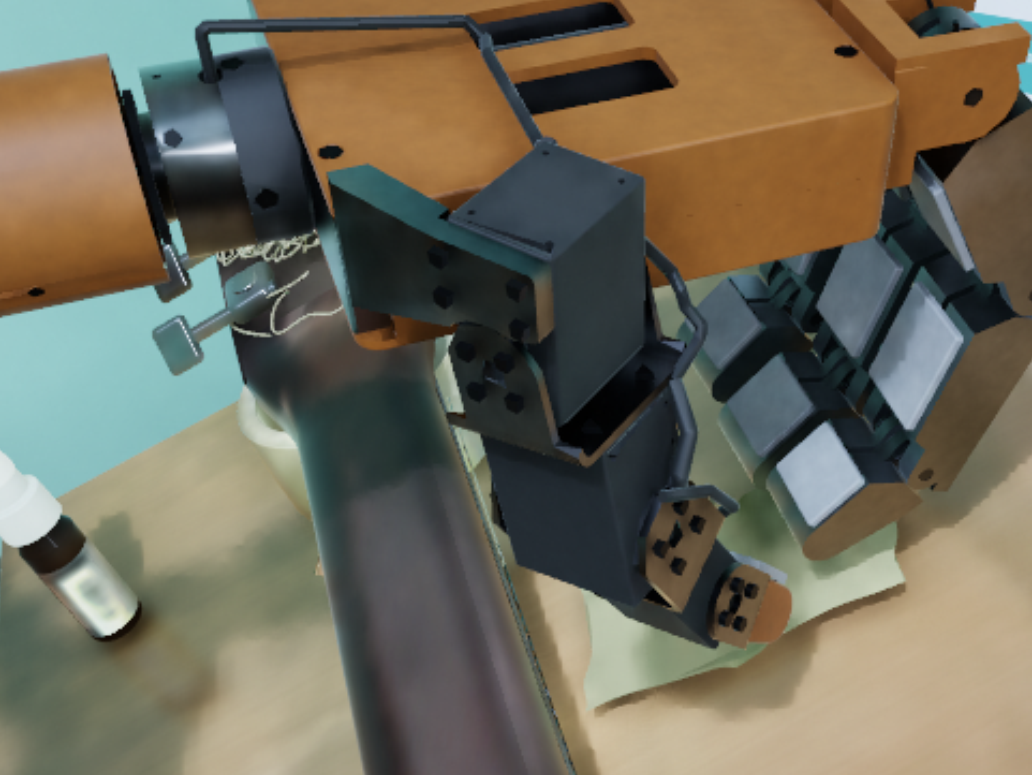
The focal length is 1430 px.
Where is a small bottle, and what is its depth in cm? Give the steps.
Pixel: (69, 557)
Endpoints: (39, 577), (85, 534)
Size in the image = sqrt((85 - 39)^2 + (577 - 534)^2) = 63 px
Real size ≈ 2.3 cm
Depth = focal length * real size / size in the image = 1430 * 2.3 / 63 = 52.2 cm
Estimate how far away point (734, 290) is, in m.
0.461
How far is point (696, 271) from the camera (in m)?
0.317
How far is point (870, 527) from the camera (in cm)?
42.0
